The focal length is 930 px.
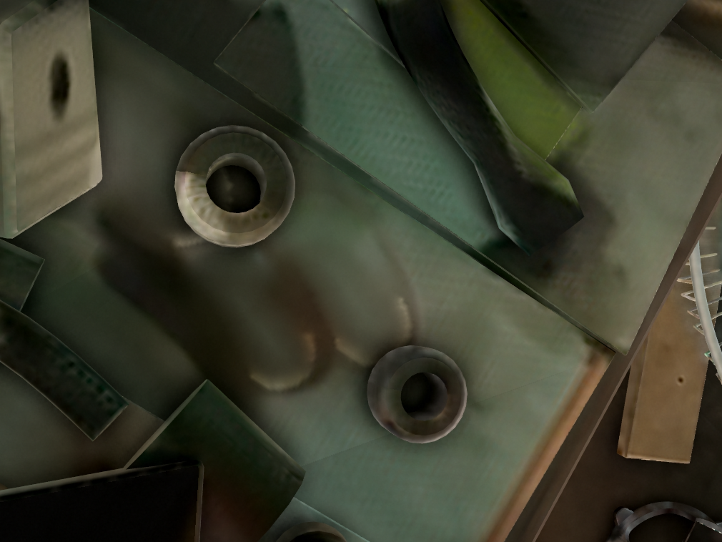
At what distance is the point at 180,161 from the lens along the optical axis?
0.184m

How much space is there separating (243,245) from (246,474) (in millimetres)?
48

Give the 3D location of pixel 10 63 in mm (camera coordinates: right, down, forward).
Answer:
(-57, -34, 152)

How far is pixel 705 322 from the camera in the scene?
1.622ft

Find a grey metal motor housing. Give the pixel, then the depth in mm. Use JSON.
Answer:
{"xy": [623, 515], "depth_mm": 573}

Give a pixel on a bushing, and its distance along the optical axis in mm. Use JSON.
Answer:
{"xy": [264, 164], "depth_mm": 185}

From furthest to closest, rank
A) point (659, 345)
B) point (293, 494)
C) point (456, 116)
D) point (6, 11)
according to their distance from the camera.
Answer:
point (659, 345), point (456, 116), point (293, 494), point (6, 11)

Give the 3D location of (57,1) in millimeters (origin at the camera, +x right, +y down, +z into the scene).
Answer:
(-52, -46, 160)

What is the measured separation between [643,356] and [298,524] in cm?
39.0

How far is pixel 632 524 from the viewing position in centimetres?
56.7

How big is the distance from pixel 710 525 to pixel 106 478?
0.476m

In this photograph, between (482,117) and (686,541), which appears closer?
(482,117)

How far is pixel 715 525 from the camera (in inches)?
21.82

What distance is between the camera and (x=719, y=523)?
0.580 meters

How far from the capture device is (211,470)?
0.566ft

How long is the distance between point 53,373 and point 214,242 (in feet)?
0.139

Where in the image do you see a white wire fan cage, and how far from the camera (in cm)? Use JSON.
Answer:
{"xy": [717, 356], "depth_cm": 49.6}

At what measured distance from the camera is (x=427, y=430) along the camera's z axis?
0.629ft

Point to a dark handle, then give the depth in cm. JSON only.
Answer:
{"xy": [532, 204], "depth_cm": 20.6}

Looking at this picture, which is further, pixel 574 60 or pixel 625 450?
pixel 625 450

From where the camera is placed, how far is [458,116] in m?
0.207
